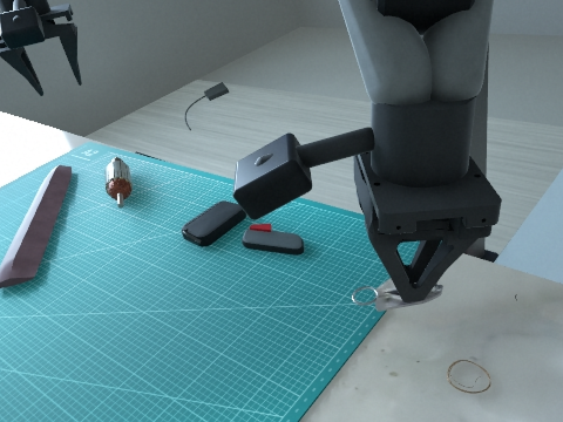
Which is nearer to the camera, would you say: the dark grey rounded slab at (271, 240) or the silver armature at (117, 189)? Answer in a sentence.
Of the two, the dark grey rounded slab at (271, 240) and the silver armature at (117, 189), the one nearest the camera is the dark grey rounded slab.
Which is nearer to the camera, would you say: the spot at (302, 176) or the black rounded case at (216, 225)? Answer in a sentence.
Of the two, the spot at (302, 176) and the black rounded case at (216, 225), the one nearest the camera is the spot at (302, 176).
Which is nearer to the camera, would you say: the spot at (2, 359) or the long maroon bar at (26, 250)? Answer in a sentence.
Of the two, the spot at (2, 359) and the long maroon bar at (26, 250), the one nearest the camera is the spot at (2, 359).
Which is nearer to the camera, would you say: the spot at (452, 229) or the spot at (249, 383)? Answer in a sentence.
Of the two, the spot at (452, 229) and the spot at (249, 383), the one nearest the camera is the spot at (452, 229).
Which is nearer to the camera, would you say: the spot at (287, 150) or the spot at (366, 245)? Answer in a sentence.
Of the two, the spot at (287, 150) and the spot at (366, 245), the one nearest the camera is the spot at (287, 150).
